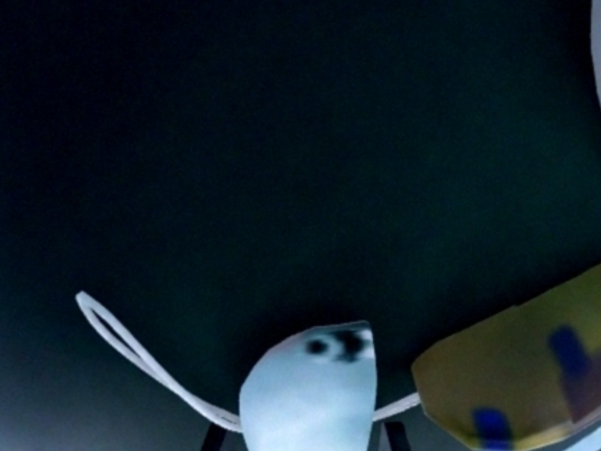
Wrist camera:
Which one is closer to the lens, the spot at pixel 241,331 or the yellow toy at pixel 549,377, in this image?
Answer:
The yellow toy at pixel 549,377
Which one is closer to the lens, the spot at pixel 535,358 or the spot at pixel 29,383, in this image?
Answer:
The spot at pixel 535,358
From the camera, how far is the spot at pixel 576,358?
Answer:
About 69 mm
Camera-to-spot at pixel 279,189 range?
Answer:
About 79 mm
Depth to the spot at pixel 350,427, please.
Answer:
About 75 mm
